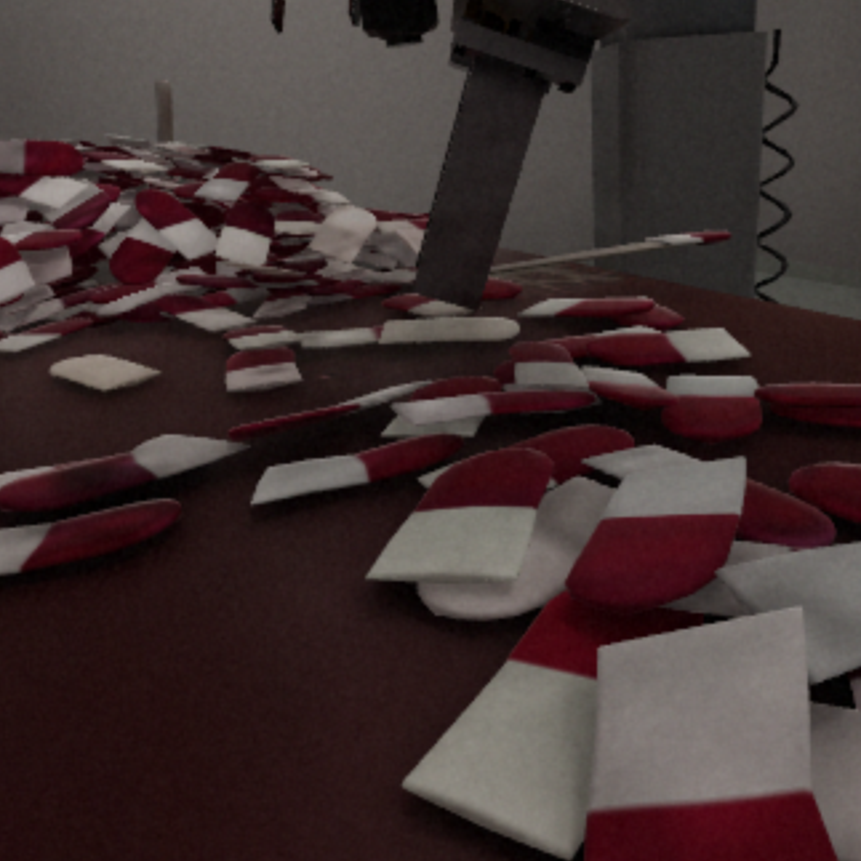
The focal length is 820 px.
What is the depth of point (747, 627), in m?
0.10
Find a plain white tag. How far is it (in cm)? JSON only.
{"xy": [443, 326], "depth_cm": 30.1}
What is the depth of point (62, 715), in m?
0.12
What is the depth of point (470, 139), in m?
0.25
